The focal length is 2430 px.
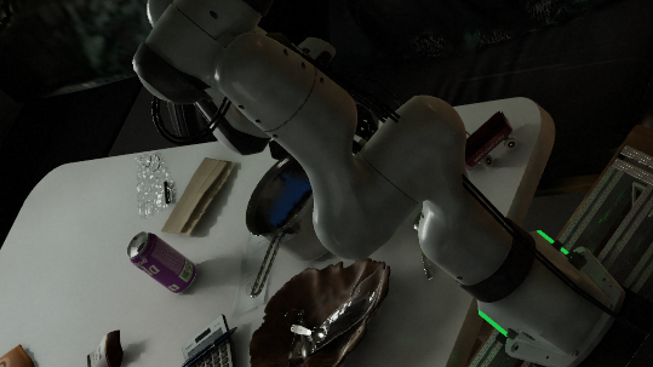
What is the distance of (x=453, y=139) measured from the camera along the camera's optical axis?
10.714 feet

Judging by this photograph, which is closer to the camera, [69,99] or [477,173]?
[477,173]

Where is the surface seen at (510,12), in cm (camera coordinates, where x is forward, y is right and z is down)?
(446.0, 33.8, -31.4)

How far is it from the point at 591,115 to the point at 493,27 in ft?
1.327

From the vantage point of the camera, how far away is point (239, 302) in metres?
4.204

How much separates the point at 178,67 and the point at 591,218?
69.9cm

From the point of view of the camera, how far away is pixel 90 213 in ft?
15.709

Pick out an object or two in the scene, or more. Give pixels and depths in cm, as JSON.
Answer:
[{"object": "pen", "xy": [185, 365], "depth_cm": 416.0}, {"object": "purple soda can", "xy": [147, 258], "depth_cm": 430.0}, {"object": "red toy cart", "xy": [502, 131], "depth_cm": 385.1}]

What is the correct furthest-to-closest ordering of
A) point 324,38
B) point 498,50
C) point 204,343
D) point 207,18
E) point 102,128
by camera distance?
point 102,128
point 324,38
point 498,50
point 204,343
point 207,18

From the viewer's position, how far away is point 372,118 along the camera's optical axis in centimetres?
377.5

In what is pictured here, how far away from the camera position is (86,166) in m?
4.914

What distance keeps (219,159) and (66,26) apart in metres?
0.979

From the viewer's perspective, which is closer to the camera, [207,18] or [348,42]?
[207,18]

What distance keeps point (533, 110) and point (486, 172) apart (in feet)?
0.410

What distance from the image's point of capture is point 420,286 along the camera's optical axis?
3.847 m

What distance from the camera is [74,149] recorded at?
5523mm

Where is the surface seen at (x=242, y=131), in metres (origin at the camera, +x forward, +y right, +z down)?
(3.578, -0.123, -0.077)

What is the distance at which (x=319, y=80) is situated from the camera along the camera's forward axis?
3198 millimetres
